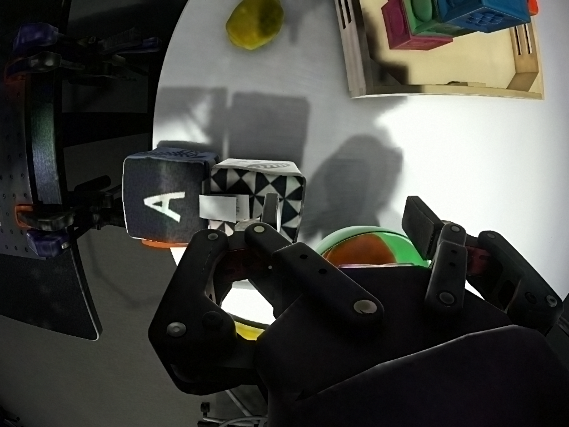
How far does the yellow fruit located at (266, 16) lie from the point of view of this shot? I need it in cm. Format: JSON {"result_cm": 21.0}
How far does the magenta cube located at (395, 21) lie from the point of view of this shot? I need it in cm. Format: JSON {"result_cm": 23.2}
How far does the surface at (15, 209) lie from the point of view of this shot? I need it in cm. Format: JSON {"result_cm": 24.4}
How far does the black block located at (153, 193) lie from the point of view of this shot? I need it in cm. Format: JSON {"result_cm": 22.4}
How far does the surface at (239, 121) lie from the point of view of this shot? I need it in cm. Format: JSON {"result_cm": 28.9}
